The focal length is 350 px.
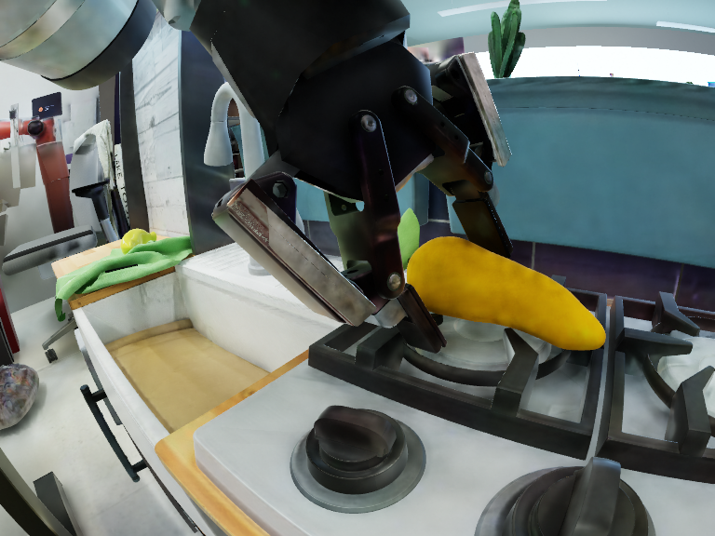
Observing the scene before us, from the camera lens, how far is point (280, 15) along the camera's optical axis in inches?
3.40

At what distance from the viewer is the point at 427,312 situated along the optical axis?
141 mm

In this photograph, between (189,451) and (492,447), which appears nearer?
(492,447)

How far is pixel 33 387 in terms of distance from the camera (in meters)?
0.891

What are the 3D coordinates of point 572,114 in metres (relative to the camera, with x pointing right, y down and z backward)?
(0.140, -0.100, -0.187)

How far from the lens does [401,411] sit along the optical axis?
0.140m

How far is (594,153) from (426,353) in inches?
6.65

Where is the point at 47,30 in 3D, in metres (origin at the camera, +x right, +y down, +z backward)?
(-0.142, -0.109, -0.091)

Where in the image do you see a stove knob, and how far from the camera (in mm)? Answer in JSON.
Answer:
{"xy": [376, 456], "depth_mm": 104}

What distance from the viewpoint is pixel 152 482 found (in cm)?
68.2

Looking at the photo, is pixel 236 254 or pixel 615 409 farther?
pixel 236 254

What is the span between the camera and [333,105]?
11.4 centimetres

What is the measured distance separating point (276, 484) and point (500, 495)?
0.249ft

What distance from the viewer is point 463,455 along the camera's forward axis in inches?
4.42

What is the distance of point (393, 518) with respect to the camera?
0.297 feet

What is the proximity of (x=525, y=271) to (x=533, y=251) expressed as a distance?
0.145 meters

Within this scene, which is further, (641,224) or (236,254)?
(236,254)

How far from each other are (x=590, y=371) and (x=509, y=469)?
0.060 m

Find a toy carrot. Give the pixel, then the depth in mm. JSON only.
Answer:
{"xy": [474, 295], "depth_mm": 154}

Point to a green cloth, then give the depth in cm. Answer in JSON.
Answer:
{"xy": [114, 270], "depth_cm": 38.6}
